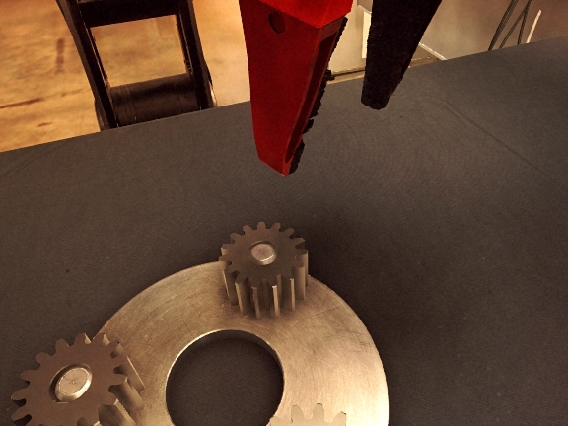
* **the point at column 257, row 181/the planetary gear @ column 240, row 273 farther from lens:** the point at column 257, row 181
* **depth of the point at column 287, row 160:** 0.147 meters
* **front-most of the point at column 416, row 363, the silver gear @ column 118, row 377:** the silver gear @ column 118, row 377
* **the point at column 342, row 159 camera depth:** 0.306 meters
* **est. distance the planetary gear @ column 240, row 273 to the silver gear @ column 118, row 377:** 0.064 meters
